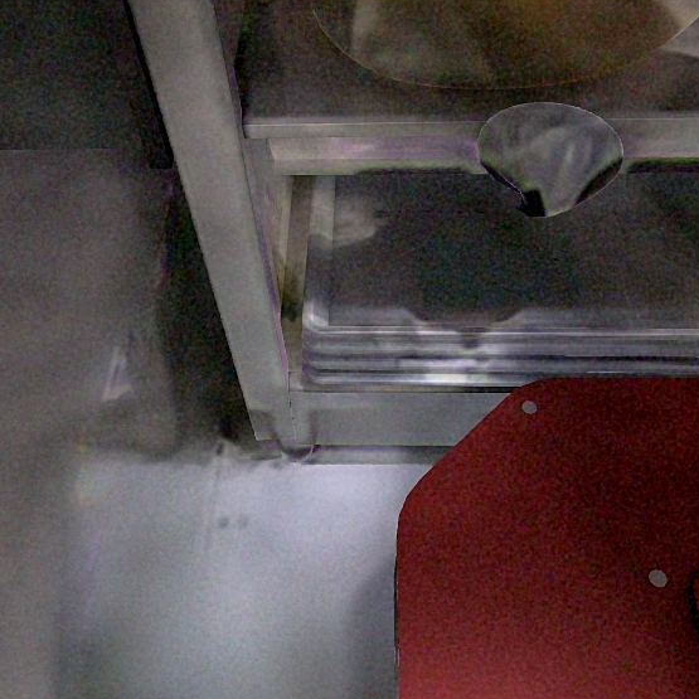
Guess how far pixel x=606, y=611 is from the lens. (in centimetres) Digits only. 51.0
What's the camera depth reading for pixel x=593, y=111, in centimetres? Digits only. 52.8
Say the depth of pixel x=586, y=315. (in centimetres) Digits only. 75.0
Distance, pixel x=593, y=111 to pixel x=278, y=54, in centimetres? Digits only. 24.9
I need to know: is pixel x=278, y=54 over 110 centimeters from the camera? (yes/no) No
